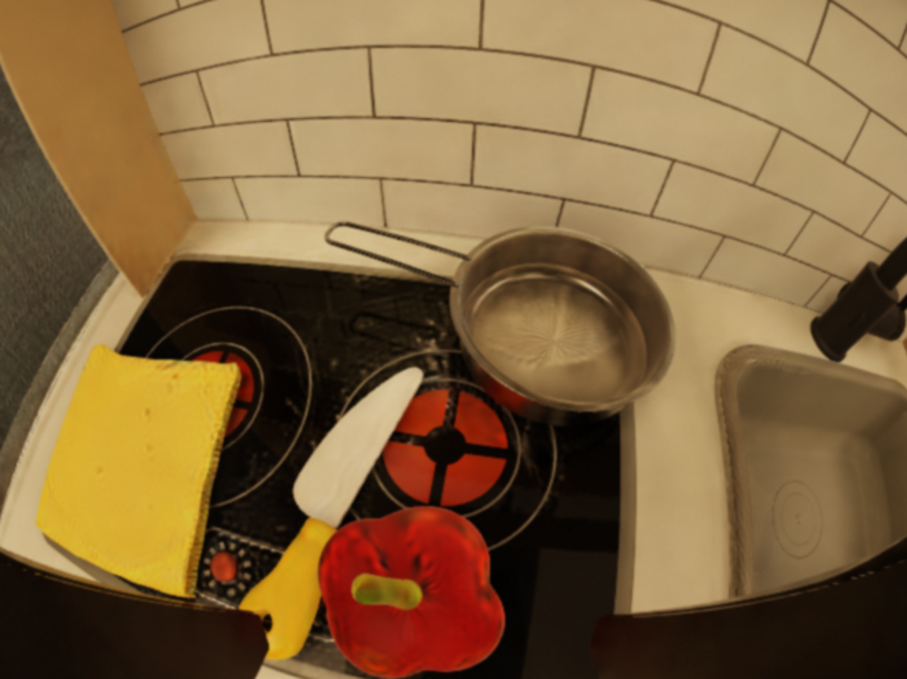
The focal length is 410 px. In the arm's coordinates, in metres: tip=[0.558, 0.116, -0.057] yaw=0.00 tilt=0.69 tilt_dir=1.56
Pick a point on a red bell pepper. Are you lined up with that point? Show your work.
Red bell pepper: at (416, 620)
Where the gripper would land, going straight down: (428, 640)
Error right in the picture ≈ -0.002 m
Error up in the picture ≈ 0.005 m
Picture right, in the arm's axes = (cos(yaw), sin(yaw)) = (cos(0.00), sin(0.00)) = (1.000, 0.000)
Picture up, in the arm's axes = (-sin(yaw), cos(yaw)) = (0.000, 1.000)
Move = error right * picture right + error up * picture up = -0.002 * (1.000, 0.000) + 0.005 * (0.000, 1.000) = (-0.002, 0.005) m
Goal = tip + move = (0.558, 0.116) + (-0.002, 0.005) = (0.556, 0.121) m
Distance to move = sqrt((-0.002)^2 + 0.005^2) = 0.005 m
Lined up (within 0.02 m)? 0.005 < 0.02, so yes
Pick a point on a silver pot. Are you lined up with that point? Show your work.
Silver pot: at (556, 325)
Where the gripper would land, going straight down: (428, 640)
Error right in the picture ≈ 0.060 m
Error up in the picture ≈ 0.128 m
Picture right, in the arm's axes = (cos(yaw), sin(yaw)) = (cos(0.00), sin(0.00)) = (1.000, 0.000)
Picture up, in the arm's axes = (-sin(yaw), cos(yaw)) = (0.000, 1.000)
Move = error right * picture right + error up * picture up = 0.060 * (1.000, 0.000) + 0.128 * (0.000, 1.000) = (0.060, 0.128) m
Goal = tip + move = (0.558, 0.116) + (0.060, 0.128) = (0.618, 0.244) m
Distance to move = sqrt(0.060^2 + 0.128^2) = 0.141 m
Lined up (within 0.02 m)? 0.141 >= 0.02, so no
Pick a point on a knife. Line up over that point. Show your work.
Knife: at (346, 462)
Where the gripper would land, going straight down: (428, 640)
Error right in the picture ≈ -0.032 m
Error up in the picture ≈ 0.060 m
Picture right, in the arm's axes = (cos(yaw), sin(yaw)) = (cos(0.00), sin(0.00)) = (1.000, 0.000)
Picture up, in the arm's axes = (-sin(yaw), cos(yaw)) = (0.000, 1.000)
Move = error right * picture right + error up * picture up = -0.032 * (1.000, 0.000) + 0.060 * (0.000, 1.000) = (-0.032, 0.060) m
Goal = tip + move = (0.558, 0.116) + (-0.032, 0.060) = (0.526, 0.176) m
Distance to move = sqrt((-0.032)^2 + 0.060^2) = 0.068 m
Lined up before the move (within 0.02 m)? 0.068 >= 0.02, so no
